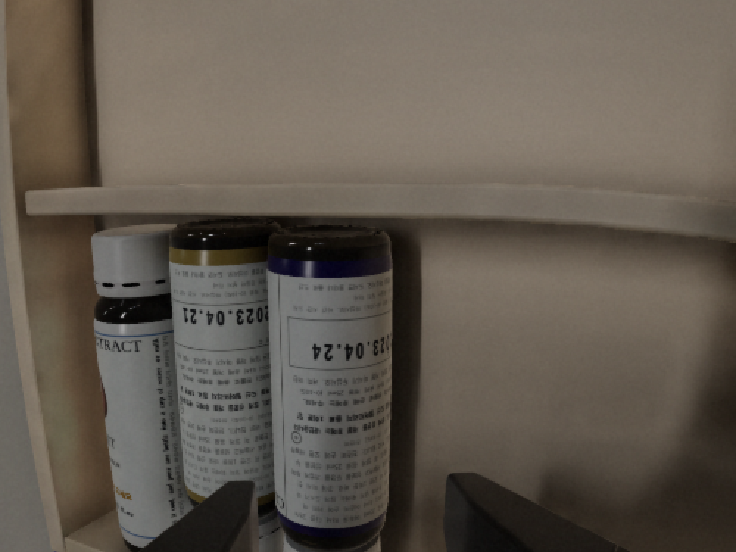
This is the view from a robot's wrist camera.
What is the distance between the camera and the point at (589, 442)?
~0.138 meters

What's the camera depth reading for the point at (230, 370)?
~0.142 meters

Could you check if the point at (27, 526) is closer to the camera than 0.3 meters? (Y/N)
Y

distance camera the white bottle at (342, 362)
~0.132 meters

